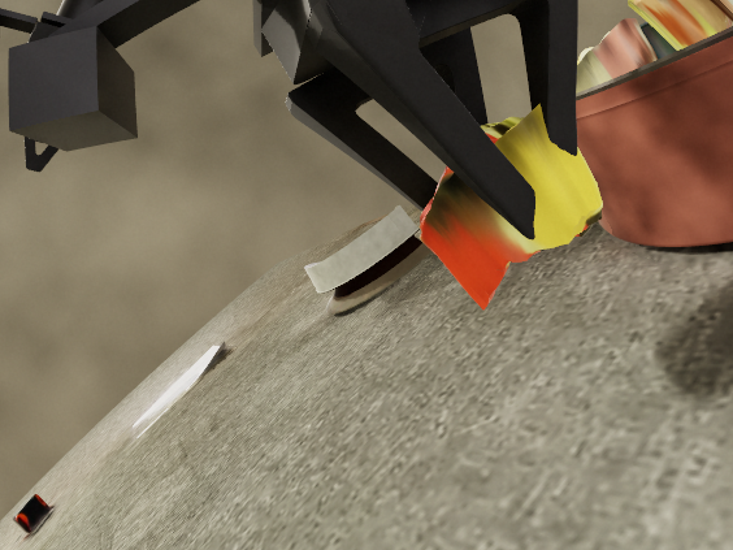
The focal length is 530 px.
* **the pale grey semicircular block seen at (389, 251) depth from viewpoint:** 439 mm.
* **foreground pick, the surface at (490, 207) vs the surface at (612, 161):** The surface at (490, 207).
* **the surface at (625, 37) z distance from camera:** 236 mm.
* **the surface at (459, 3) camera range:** 111 mm.
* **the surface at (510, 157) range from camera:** 125 mm.
